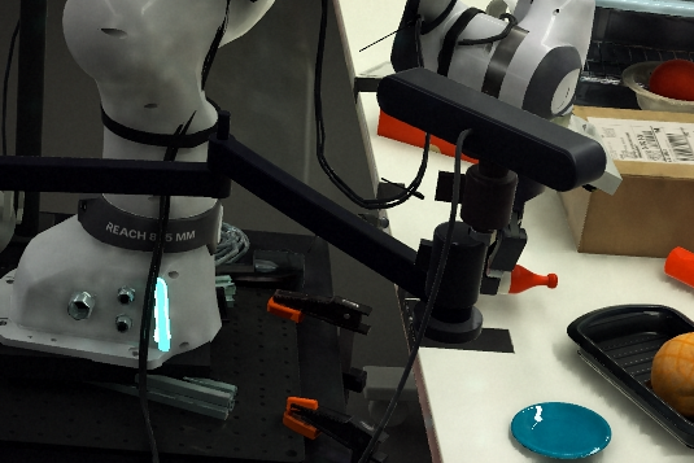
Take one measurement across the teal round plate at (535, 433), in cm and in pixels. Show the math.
True span ~ 9.9 cm
Edges: (511, 430), (610, 430)
Span in pixels = 610 - 511 = 99 px
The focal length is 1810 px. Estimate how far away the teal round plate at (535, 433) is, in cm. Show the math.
Depth = focal length * true span / span in pixels = 1810 * 9.9 / 99 = 181.0 cm
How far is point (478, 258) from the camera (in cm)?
125.8
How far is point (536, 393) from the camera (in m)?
1.865
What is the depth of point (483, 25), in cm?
179.1
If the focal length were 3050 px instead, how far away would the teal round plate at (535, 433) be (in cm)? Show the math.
Depth = focal length * true span / span in pixels = 3050 * 9.9 / 99 = 305.0 cm
